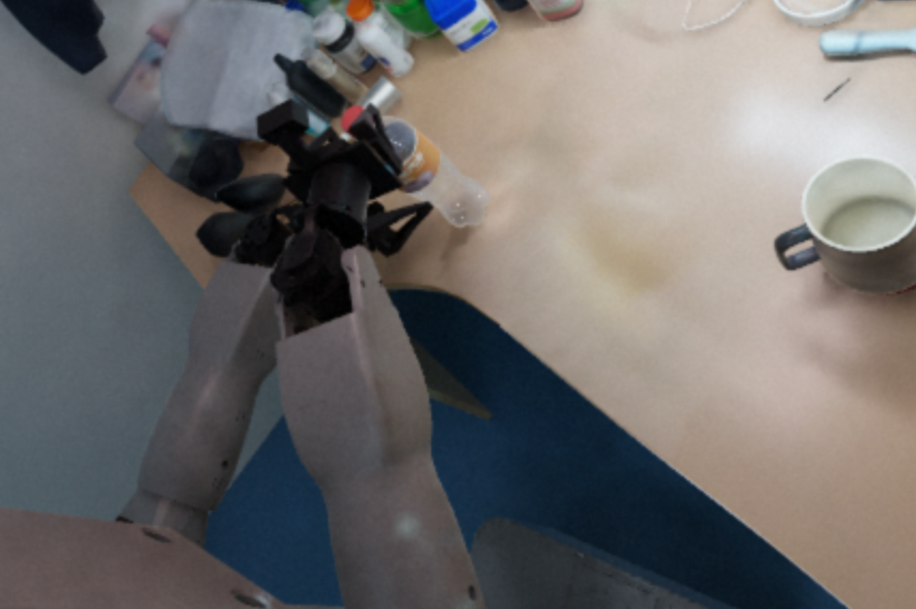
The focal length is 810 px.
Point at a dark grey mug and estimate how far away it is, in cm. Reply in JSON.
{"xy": [882, 251], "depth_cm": 65.8}
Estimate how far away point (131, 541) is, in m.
0.631
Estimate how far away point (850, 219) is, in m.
0.760
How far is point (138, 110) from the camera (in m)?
1.441
